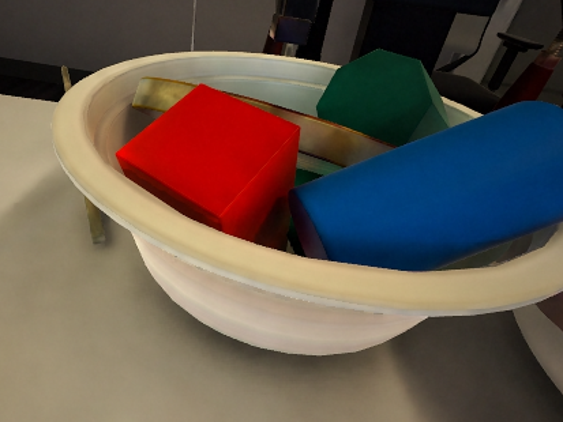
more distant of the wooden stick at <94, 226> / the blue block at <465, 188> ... the wooden stick
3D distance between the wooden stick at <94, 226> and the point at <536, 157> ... 14 centimetres
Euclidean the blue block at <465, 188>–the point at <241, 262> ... 5 centimetres
